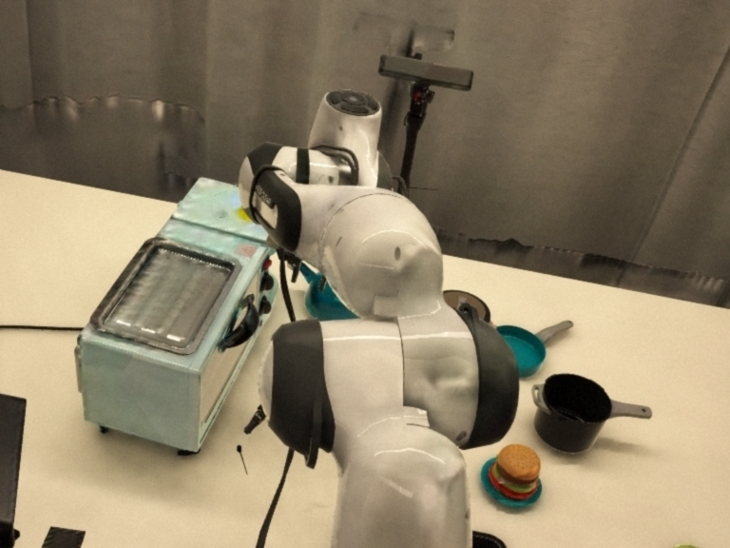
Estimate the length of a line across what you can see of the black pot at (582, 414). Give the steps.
Actual span ≈ 11.3 cm
Edges: (570, 374), (599, 433)
Span in pixels = sqrt((599 - 570)^2 + (433 - 374)^2) = 66 px
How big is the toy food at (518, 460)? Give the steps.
Actual span ≈ 6.6 cm
Edges: (500, 452), (539, 471)
Span in pixels = sqrt((539 - 500)^2 + (471 - 452)^2) = 43 px
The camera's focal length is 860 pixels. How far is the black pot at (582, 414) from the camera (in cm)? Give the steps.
Distance from the camera = focal length * actual span / span in pixels = 860 * 11.3 / 66 = 147.2 cm
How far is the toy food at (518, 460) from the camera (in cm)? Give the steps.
Distance from the camera = focal length * actual span / span in pixels = 860 * 6.6 / 43 = 132.0 cm
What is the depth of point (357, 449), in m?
0.635
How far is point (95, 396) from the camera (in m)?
1.274
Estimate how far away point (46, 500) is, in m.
1.234
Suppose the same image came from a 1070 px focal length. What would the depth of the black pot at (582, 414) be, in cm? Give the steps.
Distance from the camera = focal length * actual span / span in pixels = 1070 * 11.3 / 66 = 183.2 cm
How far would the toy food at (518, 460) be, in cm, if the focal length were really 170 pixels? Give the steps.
Distance from the camera = focal length * actual span / span in pixels = 170 * 6.6 / 43 = 26.1 cm
